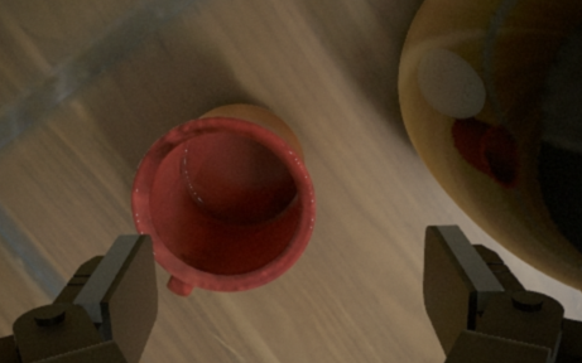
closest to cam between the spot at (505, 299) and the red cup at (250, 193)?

The nearer one is the spot at (505, 299).

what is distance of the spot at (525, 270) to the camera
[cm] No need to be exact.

41 cm from the camera.

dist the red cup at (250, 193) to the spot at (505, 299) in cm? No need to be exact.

About 30 cm.

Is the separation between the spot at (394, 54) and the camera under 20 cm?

no

